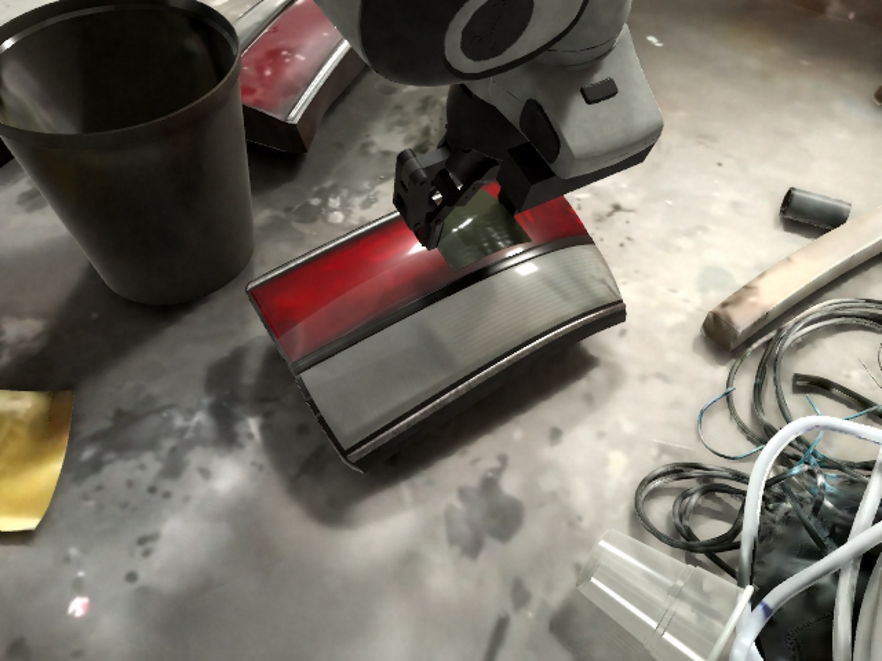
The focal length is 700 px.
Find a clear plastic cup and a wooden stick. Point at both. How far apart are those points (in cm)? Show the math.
Clear plastic cup: pixel (669, 598), depth ≈ 44.0 cm
Wooden stick: pixel (823, 260), depth ≈ 67.2 cm
Gap in the image plane ≈ 32.6 cm
Depth gap = 67.2 − 44.0 = 23.2 cm
Total distance = √(gap in the image plane² + depth gap²) = √(32.6² + 23.2²) = 40.0 cm
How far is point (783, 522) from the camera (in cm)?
52.4
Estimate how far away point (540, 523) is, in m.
0.53
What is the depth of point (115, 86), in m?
0.64
